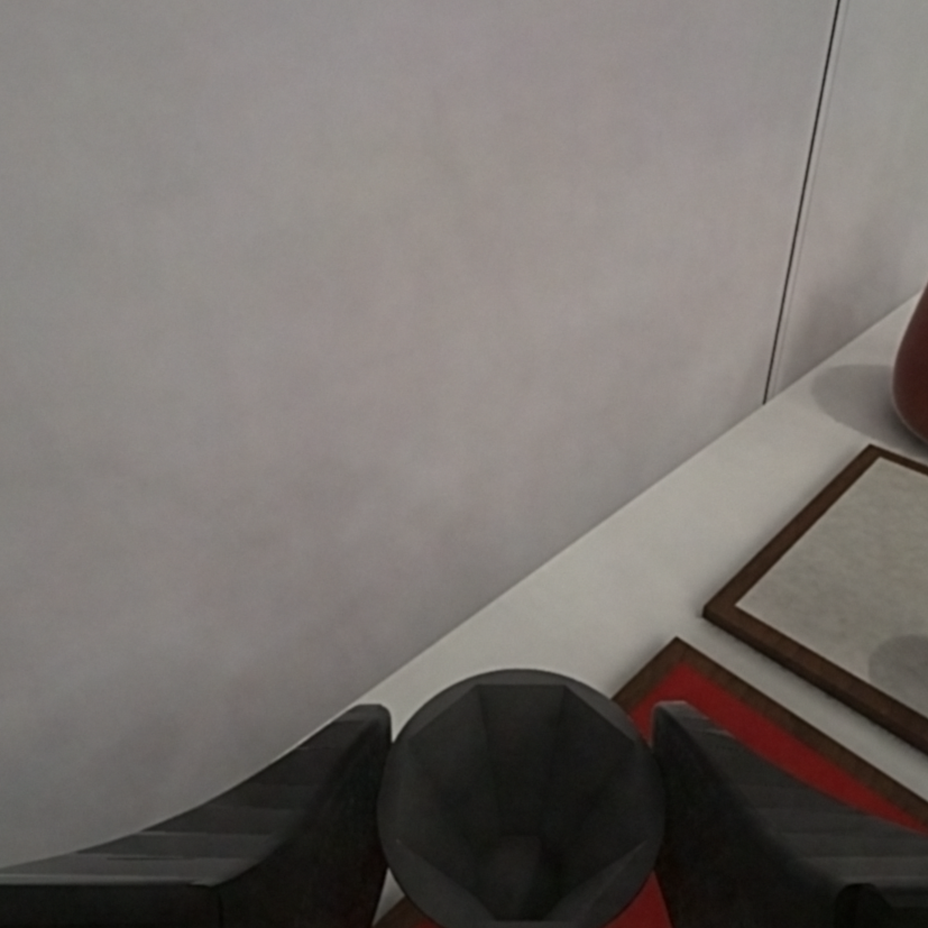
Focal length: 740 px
(1) left or right of the jaws: the white mat near (836, 591)
Answer in JSON.
Solution: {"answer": "right"}
(2) How far is the white mat near (836, 591) in front of your fingers, counting only the direction they point, in centimetres? Answer in JSON.
Solution: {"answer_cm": 14.7}
